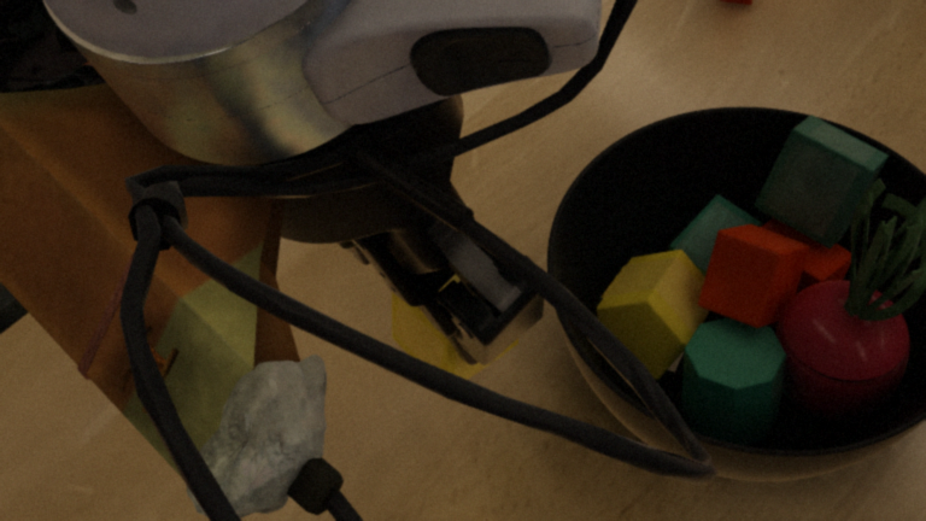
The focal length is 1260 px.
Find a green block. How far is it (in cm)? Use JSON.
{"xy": [803, 188], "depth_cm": 52.4}
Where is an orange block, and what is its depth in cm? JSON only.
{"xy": [742, 256], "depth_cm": 49.9}
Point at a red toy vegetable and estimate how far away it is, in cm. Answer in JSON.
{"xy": [854, 320], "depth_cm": 48.1}
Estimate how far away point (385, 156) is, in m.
0.334
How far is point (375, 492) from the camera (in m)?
0.515
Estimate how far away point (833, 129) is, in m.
0.532
